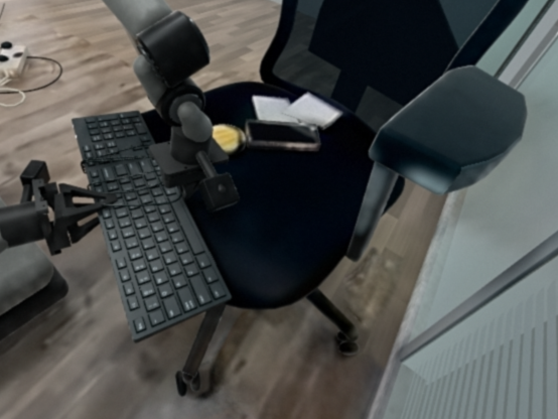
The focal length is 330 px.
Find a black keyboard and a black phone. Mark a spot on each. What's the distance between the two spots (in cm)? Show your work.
Black keyboard: at (185, 288), depth ≈ 43.2 cm
Black phone: at (293, 134), depth ≈ 71.5 cm
Gap in the image plane ≈ 28.9 cm
Depth gap = 71.5 - 43.2 = 28.3 cm
Straight-line distance = √(gap in the image plane² + depth gap²) = √(28.9² + 28.3²) = 40.4 cm
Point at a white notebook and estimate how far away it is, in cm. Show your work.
Location: (282, 106)
Opposite edges: (251, 100), (341, 114)
Span in pixels = √((341 - 251)² + (114 - 100)²) = 91 px
True span ≈ 21.2 cm
Distance = focal length × true span / span in pixels = 330 × 21.2 / 91 = 76.9 cm
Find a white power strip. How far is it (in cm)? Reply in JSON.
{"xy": [8, 60], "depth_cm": 148.5}
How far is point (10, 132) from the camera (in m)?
1.24
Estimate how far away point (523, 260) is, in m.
0.54
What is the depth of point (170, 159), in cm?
47.0
